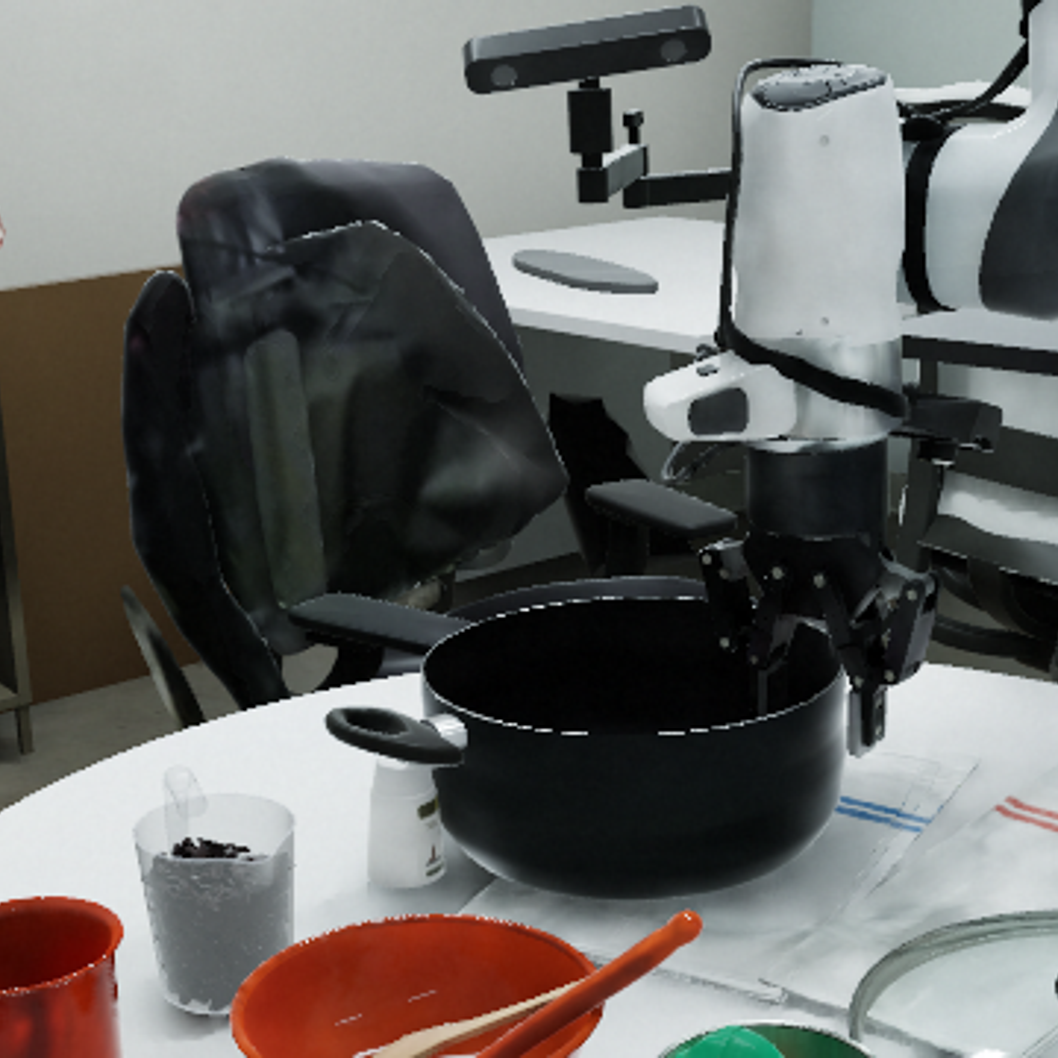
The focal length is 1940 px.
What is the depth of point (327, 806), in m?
1.191
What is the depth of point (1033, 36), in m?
0.983
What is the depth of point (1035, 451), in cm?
238.1
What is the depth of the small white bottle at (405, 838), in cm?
112.3
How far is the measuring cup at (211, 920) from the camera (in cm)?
99.6
